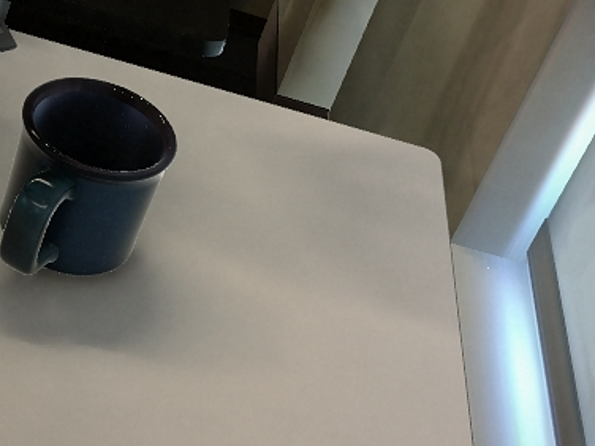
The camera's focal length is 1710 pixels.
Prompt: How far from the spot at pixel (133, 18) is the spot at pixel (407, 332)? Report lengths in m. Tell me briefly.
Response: Somewhere around 0.36 m.

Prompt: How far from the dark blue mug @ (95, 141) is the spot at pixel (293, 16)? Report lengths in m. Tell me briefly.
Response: Somewhere around 1.65 m.

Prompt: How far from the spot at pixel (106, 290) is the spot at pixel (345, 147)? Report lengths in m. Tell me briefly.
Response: Somewhere around 0.30 m.

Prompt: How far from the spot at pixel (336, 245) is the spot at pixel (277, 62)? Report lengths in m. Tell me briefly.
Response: Somewhere around 1.59 m.

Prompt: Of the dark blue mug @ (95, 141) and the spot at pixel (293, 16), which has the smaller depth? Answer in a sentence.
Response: It looks like the dark blue mug @ (95, 141) is nearer.

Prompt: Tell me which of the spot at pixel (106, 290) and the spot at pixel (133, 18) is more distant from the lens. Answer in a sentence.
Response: The spot at pixel (133, 18) is more distant.

